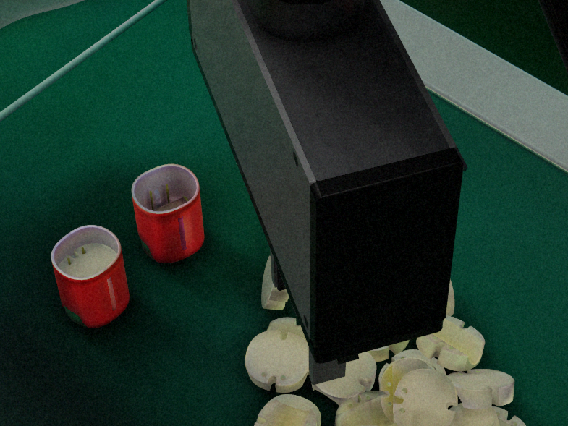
Tell me the distance from the viewpoint to the red case at 165,224. [cm] No need to be exact.
Answer:
Looks like 66 cm.
closest to cam between pixel 123,336 and pixel 530,44?
Answer:
Pixel 123,336 is the nearer one.
Is pixel 458,345 nearer the camera than pixel 532,19 is? True or false?
Answer:
True.
Tell me the distance from the camera to pixel 310,396. [cm] No need to be exact.
Answer:
About 63 cm.
I'd like to know the distance between pixel 123,336 and the red case at 165,224. [cm] No need to be exact.
Answer:
They're about 5 cm apart.
Can you tell how far pixel 412,110 is from the camera in cm? No need to be exact.
Answer:
43 cm, roughly.
Can you tell how far pixel 168,294 is from the camera in cm? No need to be exact.
Answer:
Approximately 67 cm.
